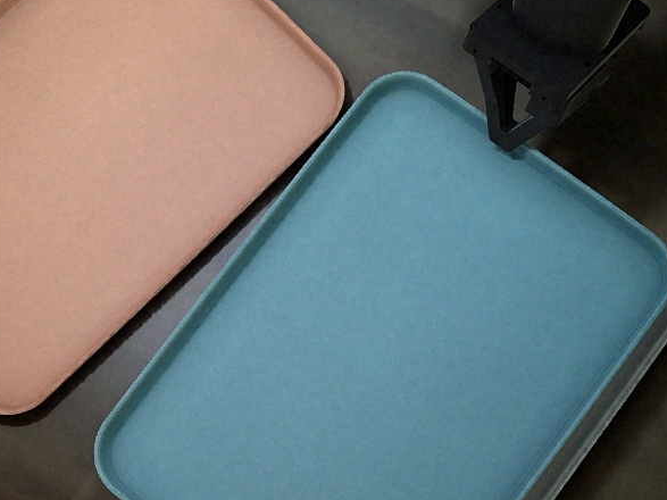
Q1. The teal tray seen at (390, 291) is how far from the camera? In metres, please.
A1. 1.011 m.

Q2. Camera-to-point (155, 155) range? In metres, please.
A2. 1.093 m.

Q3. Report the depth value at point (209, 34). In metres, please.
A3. 1.108 m.

